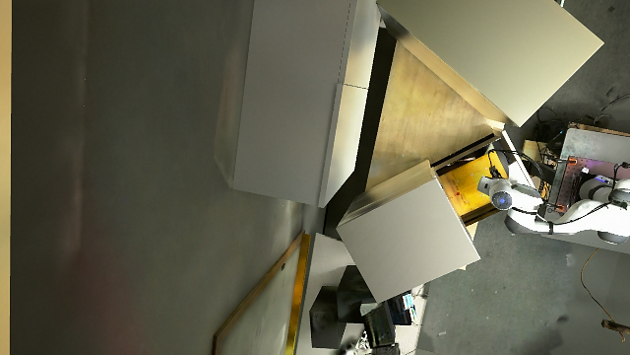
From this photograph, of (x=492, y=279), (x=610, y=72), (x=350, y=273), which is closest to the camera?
(x=350, y=273)

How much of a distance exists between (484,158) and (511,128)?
1.105m

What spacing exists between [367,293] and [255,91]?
1.451 meters

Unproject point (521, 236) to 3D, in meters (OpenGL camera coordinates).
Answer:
(1.512, -0.429, -3.276)

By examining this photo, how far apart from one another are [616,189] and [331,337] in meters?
1.601

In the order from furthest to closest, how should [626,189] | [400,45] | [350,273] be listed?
[350,273] > [400,45] > [626,189]

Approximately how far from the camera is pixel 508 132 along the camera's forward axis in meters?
3.176

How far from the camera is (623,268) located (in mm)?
3162

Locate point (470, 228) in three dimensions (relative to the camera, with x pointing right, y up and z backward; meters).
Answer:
(0.860, -0.281, -2.477)

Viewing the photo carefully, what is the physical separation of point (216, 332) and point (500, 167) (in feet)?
5.123

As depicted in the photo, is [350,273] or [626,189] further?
[350,273]

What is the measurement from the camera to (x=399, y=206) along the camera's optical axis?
1.858 meters

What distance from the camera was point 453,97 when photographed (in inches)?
93.76

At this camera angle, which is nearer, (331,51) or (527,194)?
(331,51)

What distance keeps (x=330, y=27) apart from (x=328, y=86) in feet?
0.545

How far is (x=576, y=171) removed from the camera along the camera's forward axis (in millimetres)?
2354

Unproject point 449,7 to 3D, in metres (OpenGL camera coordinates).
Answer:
(0.483, 0.611, -1.607)

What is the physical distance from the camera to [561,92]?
10.038ft

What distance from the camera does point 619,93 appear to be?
2985 mm

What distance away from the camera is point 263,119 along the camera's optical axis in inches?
53.99

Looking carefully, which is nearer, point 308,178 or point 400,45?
point 308,178

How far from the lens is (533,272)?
330.1 cm

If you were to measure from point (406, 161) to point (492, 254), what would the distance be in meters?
1.359
